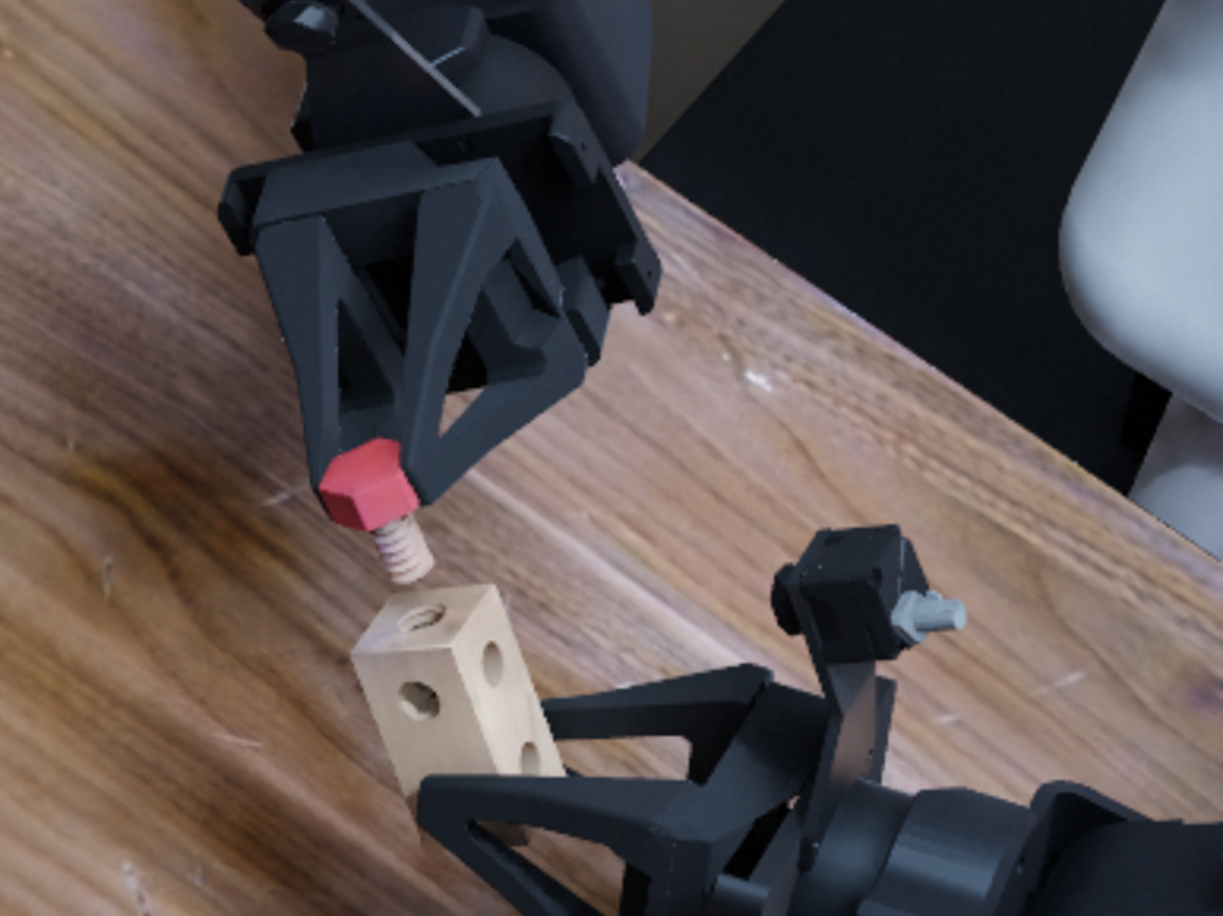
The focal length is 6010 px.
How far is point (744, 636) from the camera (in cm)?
166.1
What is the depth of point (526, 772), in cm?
152.9
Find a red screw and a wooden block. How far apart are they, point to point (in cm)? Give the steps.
Red screw: at (355, 491), depth ≈ 149.1 cm
Wooden block: at (466, 715), depth ≈ 150.2 cm
Gap in the image plane ≈ 6.2 cm
Depth gap = 150.2 - 149.1 = 1.1 cm
Distance = √(gap in the image plane² + depth gap²) = √(6.2² + 1.1²) = 6.3 cm
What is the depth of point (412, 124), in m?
1.54
